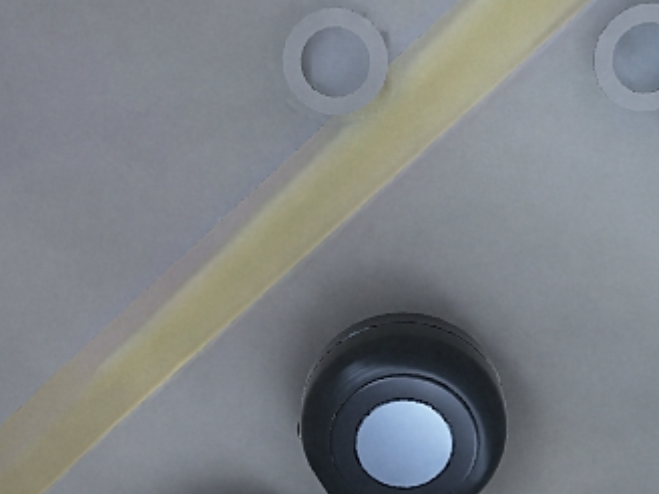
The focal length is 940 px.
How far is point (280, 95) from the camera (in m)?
0.127
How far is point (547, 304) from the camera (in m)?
0.136
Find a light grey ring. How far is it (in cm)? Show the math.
Location: (358, 101)
Endpoints: (335, 8), (335, 113)
Size in the image = 113 - 8 = 105 px
Real size ≈ 1.4 cm
Distance = focal length · real size / size in the image = 940 · 1.4 / 105 = 12.5 cm
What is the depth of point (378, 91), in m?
0.125
